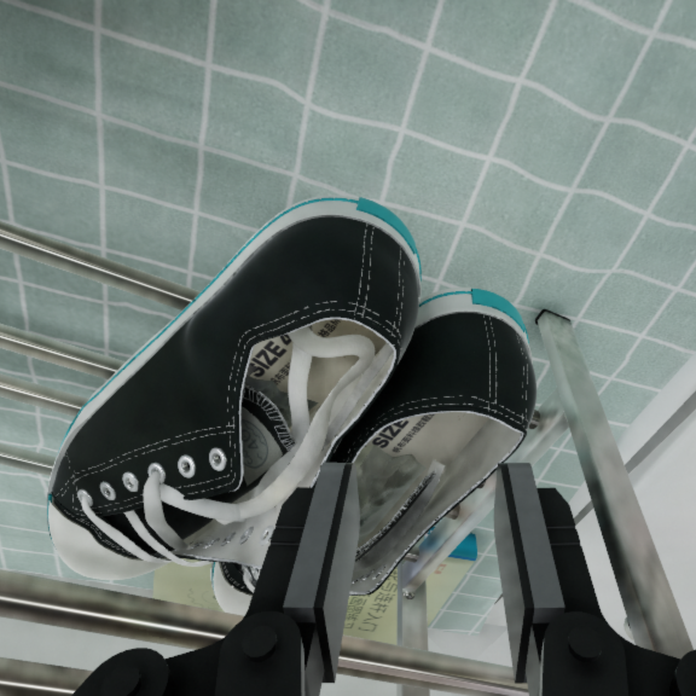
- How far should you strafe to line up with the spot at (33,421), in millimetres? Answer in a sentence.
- The horizontal offset in the image from the tool tip to the spot at (33,421) is 288mm to the left.
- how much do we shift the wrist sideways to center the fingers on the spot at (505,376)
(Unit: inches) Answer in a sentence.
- Lining my fingers up with the spot at (505,376) takes a sideways move of 1.1in to the right.
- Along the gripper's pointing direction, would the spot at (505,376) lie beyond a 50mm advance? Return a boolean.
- true
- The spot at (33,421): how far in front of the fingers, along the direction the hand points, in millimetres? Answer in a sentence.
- Looking down the gripper's axis, the fingertips are behind the spot at (33,421) by 242mm.
